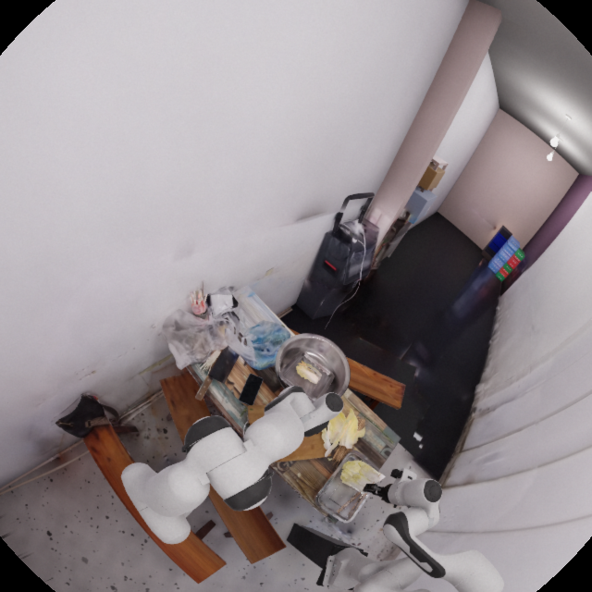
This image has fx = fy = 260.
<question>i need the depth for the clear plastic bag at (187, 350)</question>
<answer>About 106.6 cm</answer>
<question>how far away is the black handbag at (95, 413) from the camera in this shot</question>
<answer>About 98.0 cm</answer>
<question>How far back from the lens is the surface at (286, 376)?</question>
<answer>About 110.9 cm</answer>
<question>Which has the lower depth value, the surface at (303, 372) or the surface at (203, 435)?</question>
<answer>The surface at (203, 435)</answer>
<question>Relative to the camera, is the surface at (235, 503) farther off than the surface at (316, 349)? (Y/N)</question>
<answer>N</answer>
